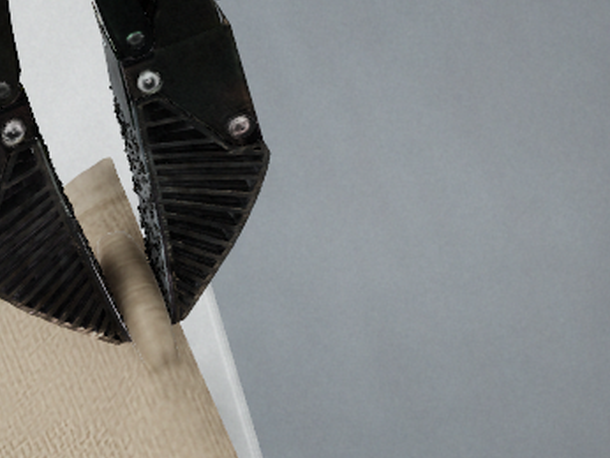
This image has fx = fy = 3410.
1. Depth-wise, which is further back, the point at 596,374 or the point at 36,286?
point at 596,374
2. I need the actual distance from the point at 473,296 to the point at 335,48, not the on-screen one. I need it in meters. Number only.
0.16
3. Give me the depth of the point at 360,39. I need it in meters. Number only.
1.81
